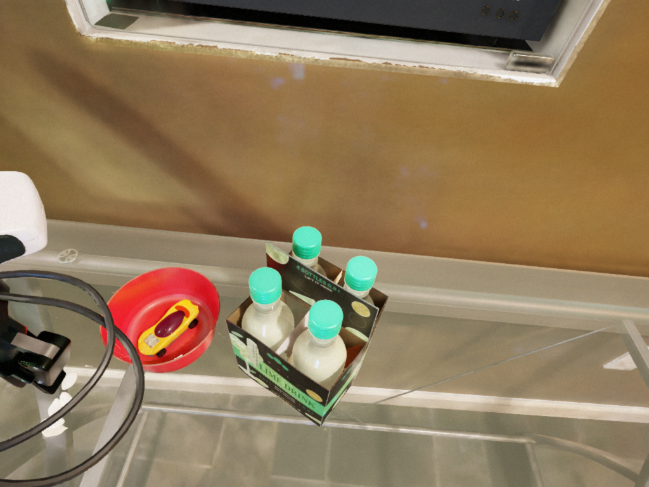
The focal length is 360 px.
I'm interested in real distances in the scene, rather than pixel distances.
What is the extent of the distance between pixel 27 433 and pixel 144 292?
10.19 inches

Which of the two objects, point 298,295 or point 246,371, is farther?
point 246,371

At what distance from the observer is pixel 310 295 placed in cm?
32.3

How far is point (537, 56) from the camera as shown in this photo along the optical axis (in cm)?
35.1

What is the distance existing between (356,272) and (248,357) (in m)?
0.148

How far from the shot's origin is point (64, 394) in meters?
0.368

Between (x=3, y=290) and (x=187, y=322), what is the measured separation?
6.89 inches

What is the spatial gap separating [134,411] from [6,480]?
5.5 centimetres

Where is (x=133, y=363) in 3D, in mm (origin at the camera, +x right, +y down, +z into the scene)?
(-115, 72, 217)

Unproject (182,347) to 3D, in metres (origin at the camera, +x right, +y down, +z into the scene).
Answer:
(-0.161, 0.118, 0.411)

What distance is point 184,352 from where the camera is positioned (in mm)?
407

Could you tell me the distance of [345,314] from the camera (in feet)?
1.014

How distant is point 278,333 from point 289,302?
1.90 inches

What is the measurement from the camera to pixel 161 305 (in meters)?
0.443

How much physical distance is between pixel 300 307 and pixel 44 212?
0.219 meters

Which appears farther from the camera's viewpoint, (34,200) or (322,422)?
(322,422)

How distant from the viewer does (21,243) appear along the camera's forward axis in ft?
0.723

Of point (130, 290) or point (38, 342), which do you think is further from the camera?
point (130, 290)

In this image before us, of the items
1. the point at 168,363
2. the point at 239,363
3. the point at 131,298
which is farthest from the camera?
the point at 131,298

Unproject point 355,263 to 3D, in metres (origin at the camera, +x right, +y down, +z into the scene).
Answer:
(0.026, 0.017, 0.301)

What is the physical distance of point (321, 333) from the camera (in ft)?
0.870

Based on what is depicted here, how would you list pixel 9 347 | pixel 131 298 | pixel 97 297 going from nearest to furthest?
pixel 97 297, pixel 9 347, pixel 131 298

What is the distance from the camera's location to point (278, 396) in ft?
1.267
